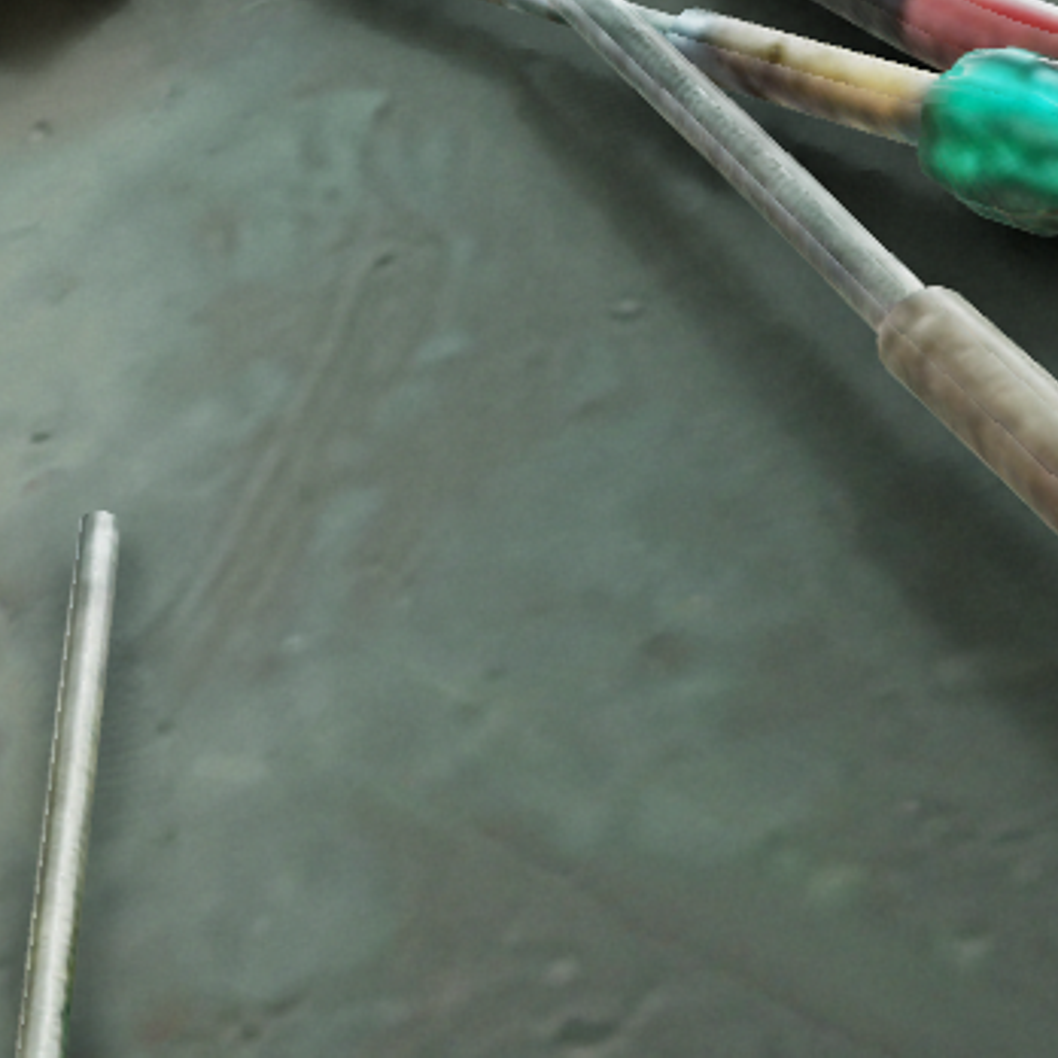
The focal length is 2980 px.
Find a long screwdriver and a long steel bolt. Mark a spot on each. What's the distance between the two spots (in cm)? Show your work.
Long screwdriver: at (959, 363), depth ≈ 34.1 cm
Long steel bolt: at (83, 740), depth ≈ 36.6 cm
Difference across the image ≈ 11.3 cm
Depth difference = 36.6 - 34.1 = 2.5 cm
Straight-line distance = √(difference across the image² + depth difference²) = √(11.3² + 2.5²) = 11.6 cm
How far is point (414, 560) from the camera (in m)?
0.377
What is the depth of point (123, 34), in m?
0.504
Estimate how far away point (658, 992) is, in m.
0.313
